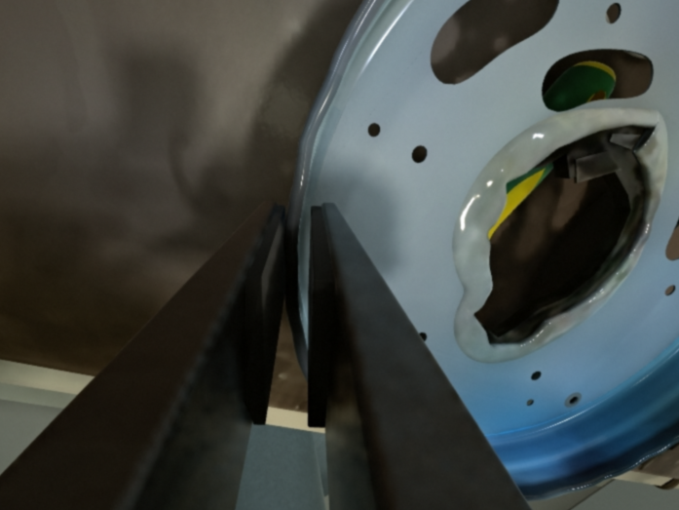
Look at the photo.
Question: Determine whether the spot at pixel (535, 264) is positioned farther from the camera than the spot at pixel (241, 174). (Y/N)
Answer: Y

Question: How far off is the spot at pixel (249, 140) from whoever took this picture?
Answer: The spot at pixel (249, 140) lies at roughly 13.4 cm from the camera.

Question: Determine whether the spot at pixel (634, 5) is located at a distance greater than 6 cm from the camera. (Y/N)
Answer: Y

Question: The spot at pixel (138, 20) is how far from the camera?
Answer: Seen from the camera, the spot at pixel (138, 20) lies at a depth of 10.8 cm.

